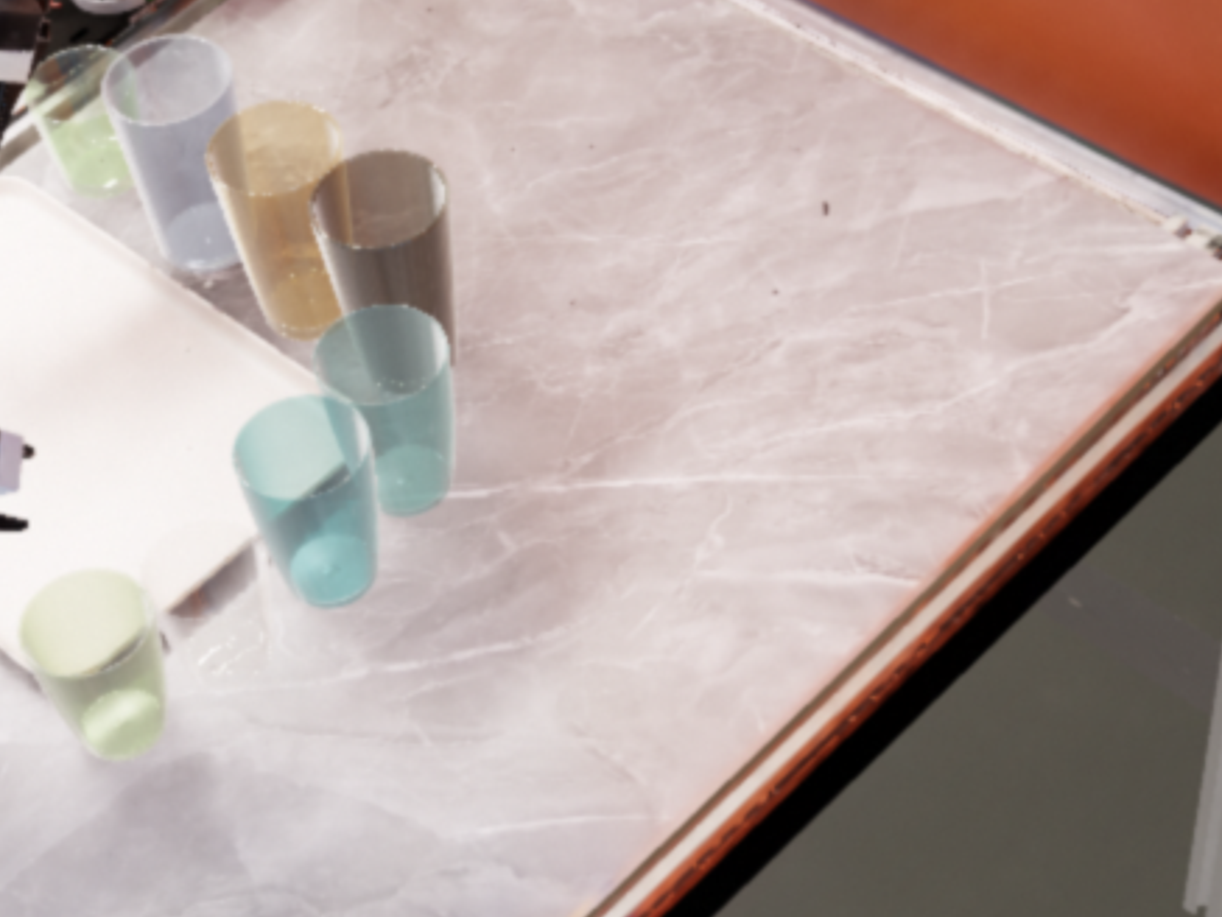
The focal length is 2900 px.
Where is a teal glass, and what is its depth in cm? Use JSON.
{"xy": [295, 459], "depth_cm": 169.6}
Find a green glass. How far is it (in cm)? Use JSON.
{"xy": [71, 630], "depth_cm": 165.7}
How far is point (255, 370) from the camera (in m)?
1.832
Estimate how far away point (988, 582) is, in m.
1.700
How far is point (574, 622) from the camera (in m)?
1.680
